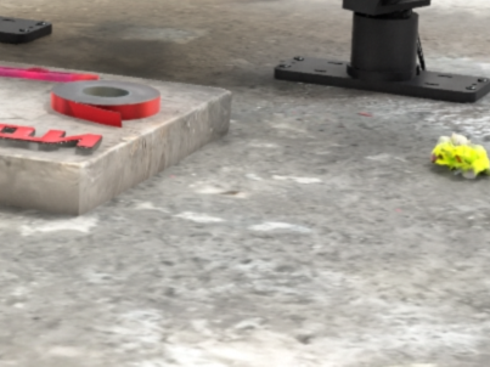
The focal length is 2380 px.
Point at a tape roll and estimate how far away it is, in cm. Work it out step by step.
Location: (74, 101)
Opposite edges: (51, 103), (160, 103)
Span in pixels = 160 − 51 = 109 px
Actual span ≈ 8.9 cm
Depth = focal length × actual span / span in pixels = 2380 × 8.9 / 109 = 194.3 cm
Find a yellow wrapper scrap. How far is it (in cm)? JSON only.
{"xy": [448, 147], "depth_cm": 194.8}
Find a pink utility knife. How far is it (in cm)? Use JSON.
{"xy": [38, 74], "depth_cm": 203.5}
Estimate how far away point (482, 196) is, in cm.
188.5
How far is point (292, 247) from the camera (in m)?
1.728
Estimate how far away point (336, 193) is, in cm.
187.2
